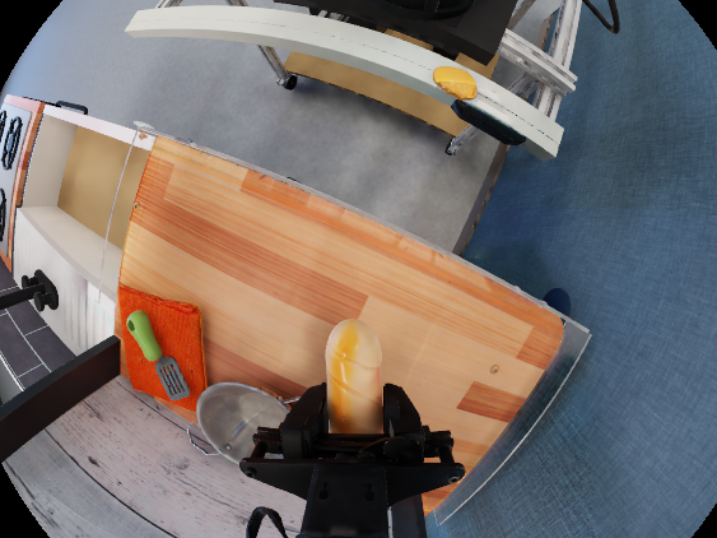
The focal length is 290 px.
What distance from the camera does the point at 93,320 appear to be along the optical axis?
21.4 centimetres

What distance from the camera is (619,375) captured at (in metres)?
0.161

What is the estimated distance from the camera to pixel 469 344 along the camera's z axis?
20.0cm

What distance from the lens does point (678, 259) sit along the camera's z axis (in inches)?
5.22

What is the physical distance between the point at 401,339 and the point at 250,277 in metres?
0.120

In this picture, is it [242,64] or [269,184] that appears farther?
[242,64]

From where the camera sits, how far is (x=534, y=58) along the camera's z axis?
0.522 ft

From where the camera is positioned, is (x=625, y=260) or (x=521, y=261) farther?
(x=521, y=261)

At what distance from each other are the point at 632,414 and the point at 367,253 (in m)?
0.256

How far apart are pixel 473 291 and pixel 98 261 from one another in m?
0.408

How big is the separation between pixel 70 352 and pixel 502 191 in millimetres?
798

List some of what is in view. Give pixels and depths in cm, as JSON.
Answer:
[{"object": "spatula", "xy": [149, 347], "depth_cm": 19.0}]

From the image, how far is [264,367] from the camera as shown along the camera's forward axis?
21.0cm

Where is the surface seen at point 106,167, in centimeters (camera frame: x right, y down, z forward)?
(-37.2, -15.1, 28.5)

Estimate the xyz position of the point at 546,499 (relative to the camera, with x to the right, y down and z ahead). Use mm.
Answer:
(173, 214, 160)

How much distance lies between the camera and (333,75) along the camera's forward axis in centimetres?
54.5

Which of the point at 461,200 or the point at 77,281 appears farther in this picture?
the point at 461,200

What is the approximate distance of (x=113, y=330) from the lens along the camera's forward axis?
215 millimetres
